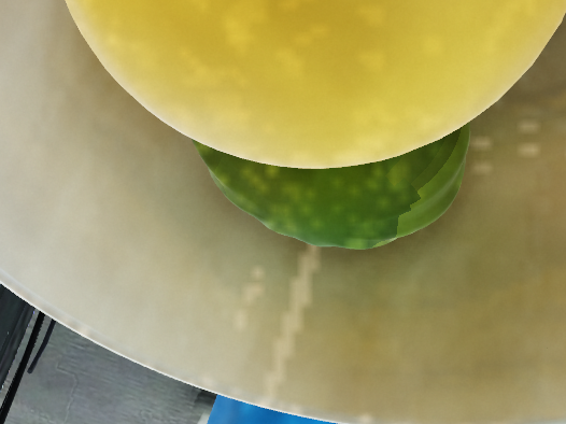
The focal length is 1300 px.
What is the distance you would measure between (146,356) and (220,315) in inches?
0.58

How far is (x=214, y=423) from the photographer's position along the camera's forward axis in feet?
1.148

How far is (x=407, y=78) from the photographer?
0.446 ft

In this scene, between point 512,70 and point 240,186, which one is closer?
point 512,70

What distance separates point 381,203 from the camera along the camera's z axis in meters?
0.193

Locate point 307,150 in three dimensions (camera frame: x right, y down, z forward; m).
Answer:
(0.003, -0.007, 0.146)

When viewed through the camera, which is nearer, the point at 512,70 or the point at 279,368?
the point at 512,70

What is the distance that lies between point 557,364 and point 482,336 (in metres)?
0.015

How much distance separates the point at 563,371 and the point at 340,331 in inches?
1.47

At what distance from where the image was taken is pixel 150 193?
0.716 feet

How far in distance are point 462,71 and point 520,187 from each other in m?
0.086

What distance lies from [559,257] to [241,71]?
9.0 centimetres

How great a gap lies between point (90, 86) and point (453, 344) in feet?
0.239

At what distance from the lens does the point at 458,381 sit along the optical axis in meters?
0.204

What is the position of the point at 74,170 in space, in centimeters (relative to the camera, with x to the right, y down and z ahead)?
(-3.4, -0.7, 21.0)

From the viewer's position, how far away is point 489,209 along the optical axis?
0.726 ft

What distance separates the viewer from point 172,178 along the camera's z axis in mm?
222

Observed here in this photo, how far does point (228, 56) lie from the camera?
134 mm

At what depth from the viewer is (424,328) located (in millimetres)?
212

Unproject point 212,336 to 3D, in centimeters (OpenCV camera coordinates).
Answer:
(-1.1, 2.0, 21.1)
